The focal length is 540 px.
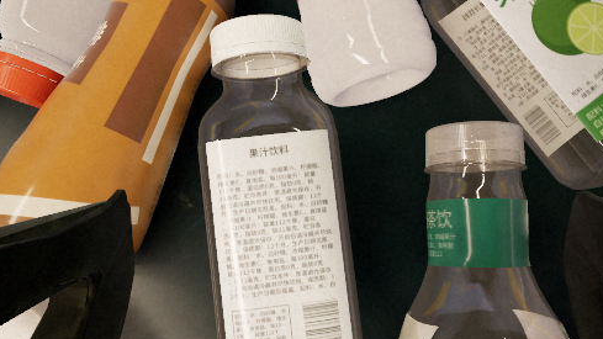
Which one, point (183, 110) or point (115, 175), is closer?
point (115, 175)

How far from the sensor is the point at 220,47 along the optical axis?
216 millimetres

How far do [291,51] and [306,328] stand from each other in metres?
0.11

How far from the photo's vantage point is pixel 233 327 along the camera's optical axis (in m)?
0.20

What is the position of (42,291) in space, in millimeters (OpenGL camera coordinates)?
(-31, -15, -67)

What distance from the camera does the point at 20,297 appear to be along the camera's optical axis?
2.47 inches

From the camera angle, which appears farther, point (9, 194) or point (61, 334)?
point (9, 194)

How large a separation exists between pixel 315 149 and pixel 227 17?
0.08 meters

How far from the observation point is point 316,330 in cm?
19.4

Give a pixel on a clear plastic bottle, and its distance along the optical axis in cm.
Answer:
[287,143], 20.0 cm

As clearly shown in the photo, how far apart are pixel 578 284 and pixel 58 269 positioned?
7.9cm

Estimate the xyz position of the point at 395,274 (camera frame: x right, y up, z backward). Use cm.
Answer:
(4.4, -4.9, -25.0)

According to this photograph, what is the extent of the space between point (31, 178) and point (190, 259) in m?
0.08

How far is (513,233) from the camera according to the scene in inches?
7.97

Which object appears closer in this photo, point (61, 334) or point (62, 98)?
point (61, 334)

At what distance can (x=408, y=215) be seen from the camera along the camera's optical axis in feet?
0.83

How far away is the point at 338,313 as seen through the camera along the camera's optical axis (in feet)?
0.64

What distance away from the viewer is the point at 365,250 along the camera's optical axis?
252 mm
